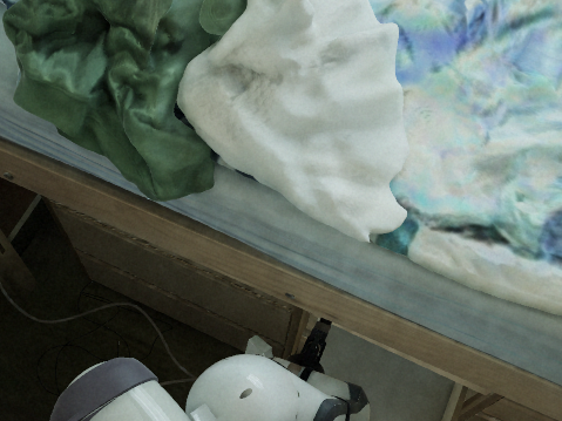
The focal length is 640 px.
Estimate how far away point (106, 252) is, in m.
1.592
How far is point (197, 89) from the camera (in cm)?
79.1
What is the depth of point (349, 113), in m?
0.764
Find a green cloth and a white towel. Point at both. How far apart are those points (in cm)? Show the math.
Green cloth: pixel (135, 1), depth ≈ 79.0 cm
White towel: pixel (306, 99), depth ≈ 76.0 cm
Gap in the image plane ≈ 24.4 cm
Depth gap = 79.0 − 76.0 = 3.0 cm
Distance = √(gap in the image plane² + depth gap²) = √(24.4² + 3.0²) = 24.6 cm
